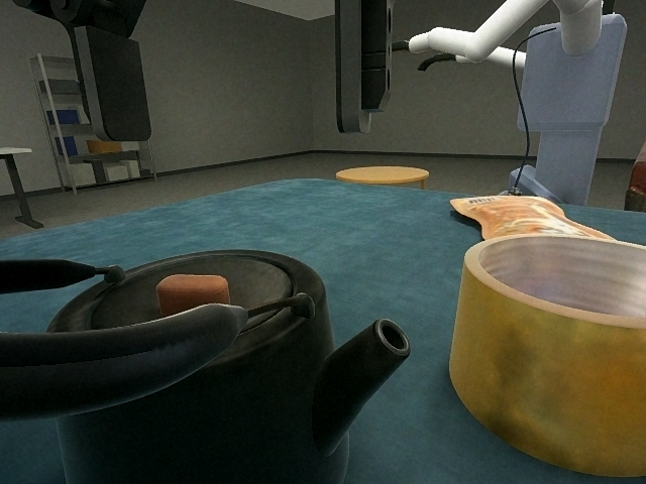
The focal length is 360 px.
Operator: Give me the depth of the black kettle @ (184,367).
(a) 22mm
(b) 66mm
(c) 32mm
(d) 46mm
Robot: (d) 46mm
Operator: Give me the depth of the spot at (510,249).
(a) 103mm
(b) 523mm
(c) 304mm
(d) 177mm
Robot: (d) 177mm
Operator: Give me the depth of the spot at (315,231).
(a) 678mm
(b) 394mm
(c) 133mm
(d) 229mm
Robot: (b) 394mm
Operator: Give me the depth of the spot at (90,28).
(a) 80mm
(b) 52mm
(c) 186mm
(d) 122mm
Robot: (d) 122mm
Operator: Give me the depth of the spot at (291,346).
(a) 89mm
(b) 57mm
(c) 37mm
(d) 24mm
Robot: (a) 89mm
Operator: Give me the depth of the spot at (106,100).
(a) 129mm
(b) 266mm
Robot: (a) 129mm
